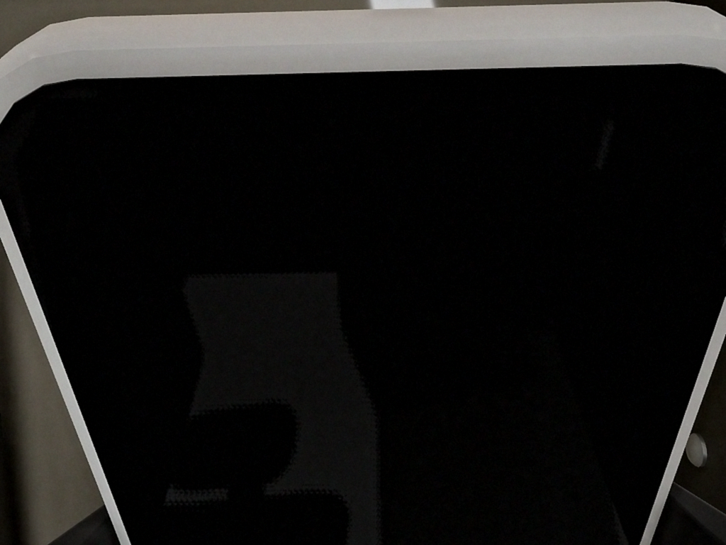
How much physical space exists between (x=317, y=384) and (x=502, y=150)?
35mm

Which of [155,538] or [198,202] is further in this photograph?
[155,538]

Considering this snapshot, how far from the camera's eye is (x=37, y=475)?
0.178m

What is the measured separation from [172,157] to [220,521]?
56 mm

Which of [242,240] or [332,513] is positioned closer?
[242,240]

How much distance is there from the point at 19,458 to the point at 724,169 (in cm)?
17.2

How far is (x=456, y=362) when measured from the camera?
8.1 centimetres

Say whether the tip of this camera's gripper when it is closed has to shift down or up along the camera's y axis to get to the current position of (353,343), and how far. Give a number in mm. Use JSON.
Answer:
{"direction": "up", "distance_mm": 31}

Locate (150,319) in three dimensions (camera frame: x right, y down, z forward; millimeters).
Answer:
(-23, 5, 77)

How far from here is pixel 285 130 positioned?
0.210 ft

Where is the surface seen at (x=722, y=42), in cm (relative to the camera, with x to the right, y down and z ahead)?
(3.1, -2.0, 6.0)

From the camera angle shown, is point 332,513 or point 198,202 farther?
point 332,513

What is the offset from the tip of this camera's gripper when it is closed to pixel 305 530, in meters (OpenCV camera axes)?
(-0.011, -0.003, -0.011)

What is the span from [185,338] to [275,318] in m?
0.011

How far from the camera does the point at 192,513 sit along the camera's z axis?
3.84 inches

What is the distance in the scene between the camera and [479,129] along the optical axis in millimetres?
64

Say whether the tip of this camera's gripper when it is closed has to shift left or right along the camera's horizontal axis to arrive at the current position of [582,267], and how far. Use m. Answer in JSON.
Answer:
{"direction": "right", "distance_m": 0.019}

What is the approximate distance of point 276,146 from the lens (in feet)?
0.213

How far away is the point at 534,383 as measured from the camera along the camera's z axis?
0.271 feet

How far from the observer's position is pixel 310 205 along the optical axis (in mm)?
69

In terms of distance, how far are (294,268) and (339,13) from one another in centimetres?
2.5

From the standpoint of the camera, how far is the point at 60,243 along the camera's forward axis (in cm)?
7.1

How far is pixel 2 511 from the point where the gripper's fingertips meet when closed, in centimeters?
11.4

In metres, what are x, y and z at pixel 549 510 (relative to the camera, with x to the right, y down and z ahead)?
(0.025, 0.032, 0.097)
